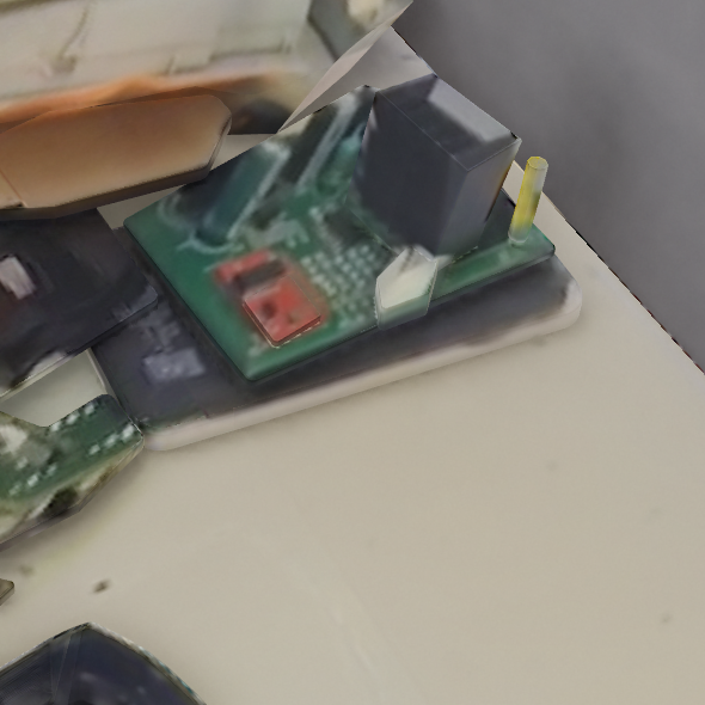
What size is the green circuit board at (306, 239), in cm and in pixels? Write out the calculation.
Physical size ≈ 6.9 cm
Opposite edges: (178, 298), (521, 141)
Apparent size = sqrt((521 - 178)^2 + (298 - 141)^2) = 377 px
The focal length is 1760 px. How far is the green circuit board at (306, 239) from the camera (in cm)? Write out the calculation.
Depth = focal length * physical size / apparent size = 1760 * 6.9 / 377 = 32.2 cm
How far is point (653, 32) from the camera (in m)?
0.32
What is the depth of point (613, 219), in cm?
35.1
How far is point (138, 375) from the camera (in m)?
0.31
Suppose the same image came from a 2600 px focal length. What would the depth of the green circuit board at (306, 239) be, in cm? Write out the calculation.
Depth = focal length * physical size / apparent size = 2600 * 6.9 / 377 = 47.6 cm
